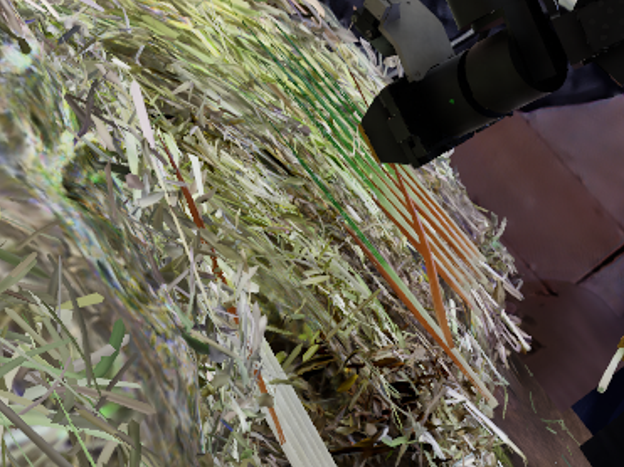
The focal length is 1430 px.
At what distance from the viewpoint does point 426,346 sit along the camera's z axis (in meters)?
1.697

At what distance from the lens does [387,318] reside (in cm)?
163.6

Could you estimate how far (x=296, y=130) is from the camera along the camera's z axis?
1.771 meters

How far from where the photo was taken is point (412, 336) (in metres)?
1.661

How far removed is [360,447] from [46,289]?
697mm

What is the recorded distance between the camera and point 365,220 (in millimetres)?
1761

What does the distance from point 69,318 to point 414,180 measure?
1.313 metres

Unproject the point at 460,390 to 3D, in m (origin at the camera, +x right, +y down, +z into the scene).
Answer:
(0.173, 0.183, 1.693)

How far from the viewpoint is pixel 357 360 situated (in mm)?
1560

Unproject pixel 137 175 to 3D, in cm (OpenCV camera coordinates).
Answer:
(-11.4, -3.8, 92.9)

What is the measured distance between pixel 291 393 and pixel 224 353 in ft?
1.436

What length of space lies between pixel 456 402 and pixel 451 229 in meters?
0.438

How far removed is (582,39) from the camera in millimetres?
993

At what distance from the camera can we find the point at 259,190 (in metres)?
1.542

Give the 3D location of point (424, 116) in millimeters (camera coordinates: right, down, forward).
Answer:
(85, -89, 1089)

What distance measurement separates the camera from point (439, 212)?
2099mm

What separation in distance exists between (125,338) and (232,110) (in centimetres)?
87.2
